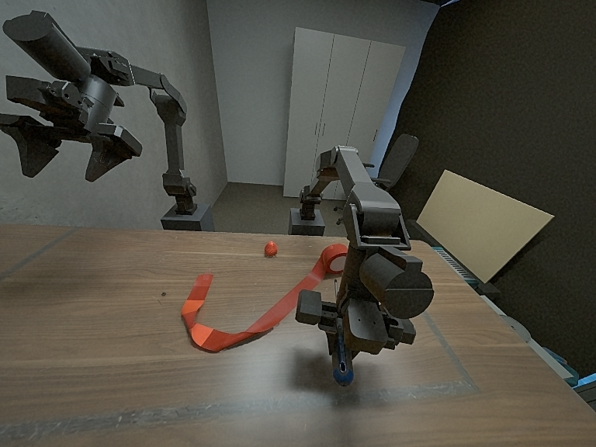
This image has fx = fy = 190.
<question>Distance from the red ribbon at (336, 254) to pixel (73, 427) (cm)? Answer in a sentence.</question>
<answer>I get 53.7 centimetres.</answer>
<question>Distance from pixel (174, 252) to pixel (101, 90) (cm)? Answer in a sentence.</question>
<answer>I get 40.2 centimetres.</answer>
<question>Distance from pixel (468, 422) to pixel (406, 330) (cm)? Answer in a sentence.</question>
<answer>I get 22.2 centimetres.</answer>
<question>Distance from pixel (223, 434) to pixel (85, 375) (cm)? Answer in a sentence.</question>
<answer>I get 25.7 centimetres.</answer>
<question>i need the depth for pixel (174, 252)
[cm] Tell me briefly.</question>
<answer>Maybe 56.4 centimetres.</answer>
<question>How far from the camera would you say the red ribbon at (336, 254) is (cm)? Tell me briefly.</question>
<answer>51.4 centimetres, roughly.</answer>
